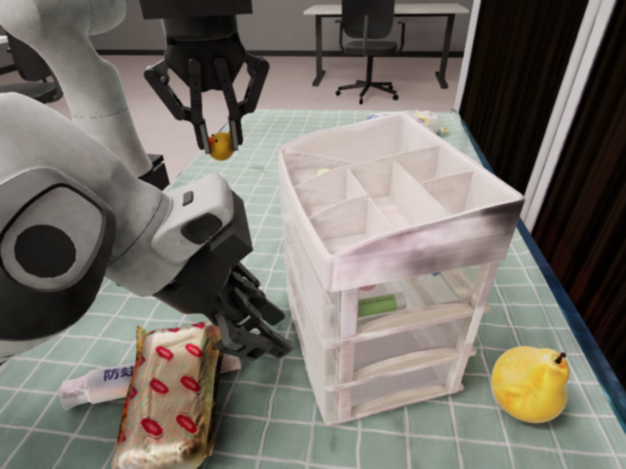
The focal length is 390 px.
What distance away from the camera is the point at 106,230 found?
0.866ft

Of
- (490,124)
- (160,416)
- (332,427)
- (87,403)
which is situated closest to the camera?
(160,416)

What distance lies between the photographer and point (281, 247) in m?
0.65

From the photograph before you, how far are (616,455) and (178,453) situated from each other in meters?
0.41

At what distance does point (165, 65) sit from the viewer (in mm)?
407

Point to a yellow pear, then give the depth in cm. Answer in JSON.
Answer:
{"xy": [532, 396], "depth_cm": 36.9}

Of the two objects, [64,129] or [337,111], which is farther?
[337,111]

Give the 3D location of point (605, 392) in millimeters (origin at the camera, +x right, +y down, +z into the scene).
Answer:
(320, 174, 427)

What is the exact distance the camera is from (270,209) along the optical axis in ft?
2.48

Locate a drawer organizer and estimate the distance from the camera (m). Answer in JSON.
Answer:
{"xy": [402, 216], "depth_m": 0.374}

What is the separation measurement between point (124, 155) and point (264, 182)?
306mm

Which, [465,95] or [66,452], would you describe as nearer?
[66,452]

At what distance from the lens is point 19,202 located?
8.88 inches

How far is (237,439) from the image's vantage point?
391 millimetres

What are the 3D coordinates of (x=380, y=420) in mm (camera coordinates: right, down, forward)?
(70, 193, 403)

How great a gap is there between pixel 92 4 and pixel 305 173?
581 mm

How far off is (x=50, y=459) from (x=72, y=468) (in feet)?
0.09

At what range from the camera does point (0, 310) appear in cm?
20.9

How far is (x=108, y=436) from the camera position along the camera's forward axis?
397mm

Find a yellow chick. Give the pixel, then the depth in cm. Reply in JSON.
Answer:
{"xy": [220, 147], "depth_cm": 46.5}
